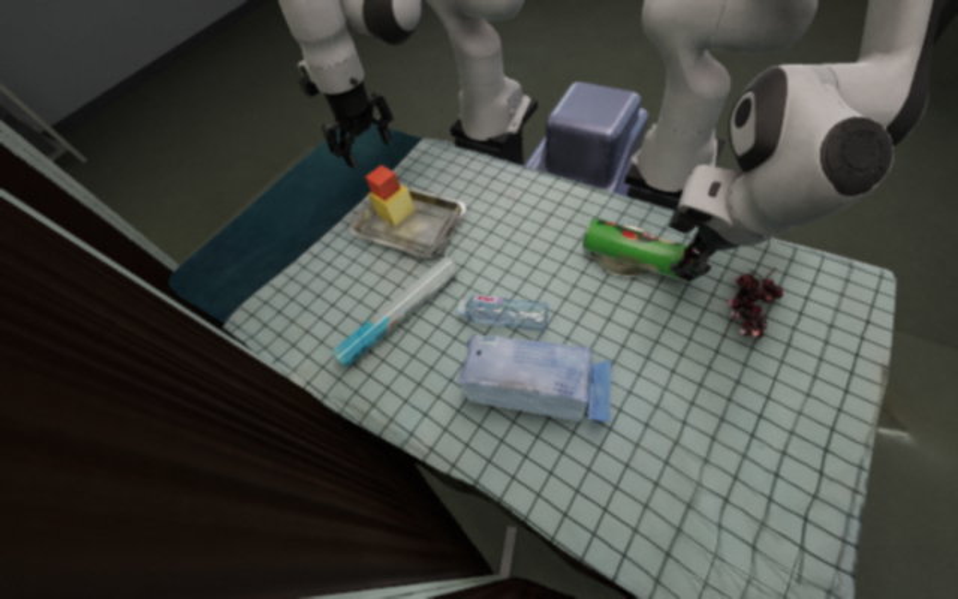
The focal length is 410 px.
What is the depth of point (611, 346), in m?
0.765
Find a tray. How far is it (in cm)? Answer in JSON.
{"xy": [422, 225], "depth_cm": 98.9}
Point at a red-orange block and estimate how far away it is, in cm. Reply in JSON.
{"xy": [380, 183], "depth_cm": 91.3}
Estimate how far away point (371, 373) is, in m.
0.796
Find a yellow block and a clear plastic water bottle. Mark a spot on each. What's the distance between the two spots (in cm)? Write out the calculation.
Yellow block: pixel (395, 211), depth ≈ 97.3 cm
Clear plastic water bottle: pixel (490, 306), depth ≈ 78.1 cm
Difference across the image ≈ 31.0 cm
Depth difference = 97.3 - 78.1 = 19.2 cm
Straight-line distance = √(difference across the image² + depth difference²) = √(31.0² + 19.2²) = 36.5 cm
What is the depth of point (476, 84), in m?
0.997
